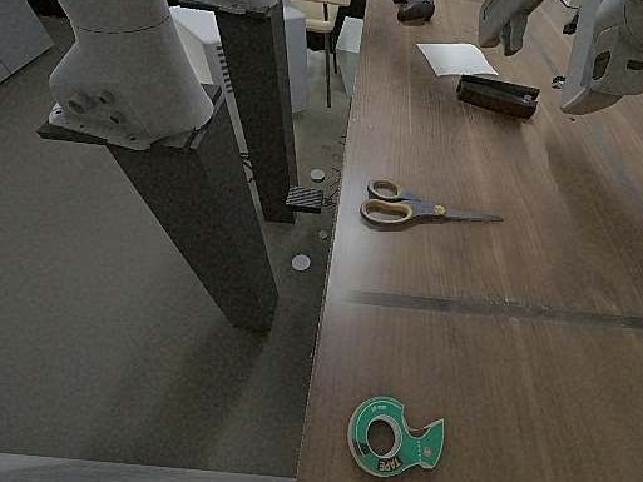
The estimated depth of the black stapler at (493, 100) from the camera is 54 cm.
The estimated distance from the scissors at (421, 208) to the black stapler at (493, 100) is 32 cm.
The estimated depth of the scissors at (421, 208) from the camera is 41 cm.
The spot at pixel (59, 138) appears at a camera distance of 50 cm.
The distance between the lens and the spot at pixel (436, 214) is 40 cm.
The white square sheet at (468, 61) sits 66 cm from the camera.
From where the picture was taken, the spot at pixel (137, 266) is about 138 cm away.
